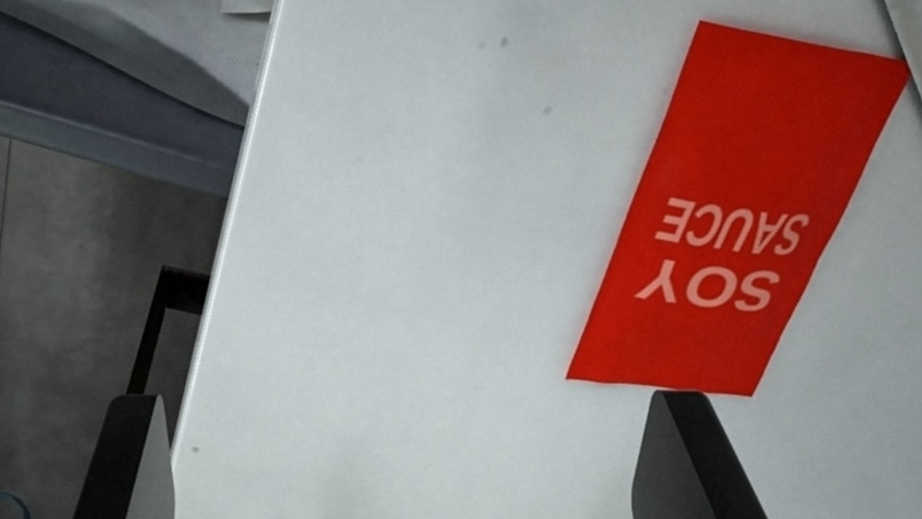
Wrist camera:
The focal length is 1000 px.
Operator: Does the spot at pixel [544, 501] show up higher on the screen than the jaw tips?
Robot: No.
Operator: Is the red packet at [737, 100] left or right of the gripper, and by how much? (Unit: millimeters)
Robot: Roughly 71 millimeters right.
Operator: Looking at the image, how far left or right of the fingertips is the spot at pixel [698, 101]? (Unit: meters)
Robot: Roughly 0.064 meters right for the spot at pixel [698, 101].
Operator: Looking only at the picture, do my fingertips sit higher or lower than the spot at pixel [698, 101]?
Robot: The fingertips are lower in the picture.
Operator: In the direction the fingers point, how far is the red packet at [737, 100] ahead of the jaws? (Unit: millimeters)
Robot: 86 millimeters in the pointing direction.
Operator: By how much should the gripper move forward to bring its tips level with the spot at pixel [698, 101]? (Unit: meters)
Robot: 0.087 meters or so.
